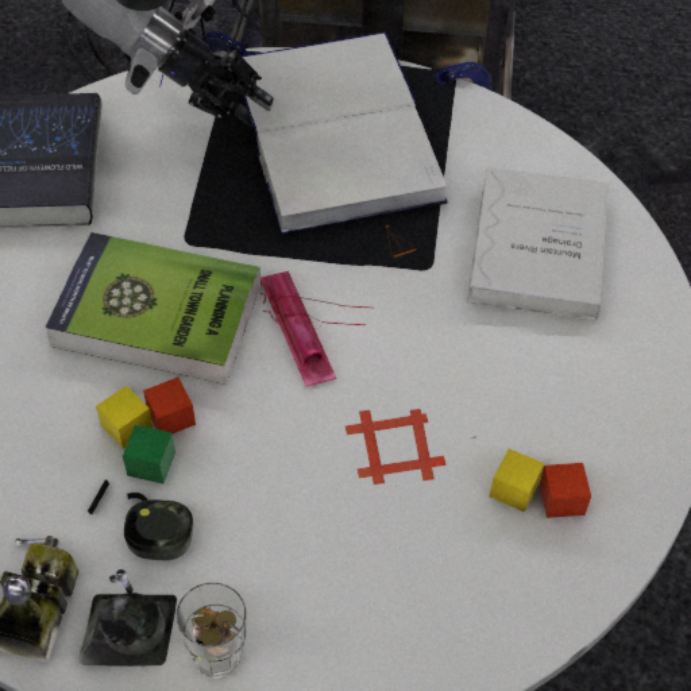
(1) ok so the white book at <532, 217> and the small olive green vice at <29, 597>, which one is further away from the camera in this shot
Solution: The white book.
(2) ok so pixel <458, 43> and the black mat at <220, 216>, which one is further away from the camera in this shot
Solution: Pixel <458, 43>.
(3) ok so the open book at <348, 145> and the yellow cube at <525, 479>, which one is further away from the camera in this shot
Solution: The open book.
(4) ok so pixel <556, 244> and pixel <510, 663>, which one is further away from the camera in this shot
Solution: Pixel <556, 244>.
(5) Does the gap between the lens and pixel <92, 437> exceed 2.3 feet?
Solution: Yes.
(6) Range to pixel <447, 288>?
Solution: Approximately 6.0 feet.
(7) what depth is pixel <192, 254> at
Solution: Approximately 6.0 feet.
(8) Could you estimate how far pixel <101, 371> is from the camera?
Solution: Approximately 5.7 feet.
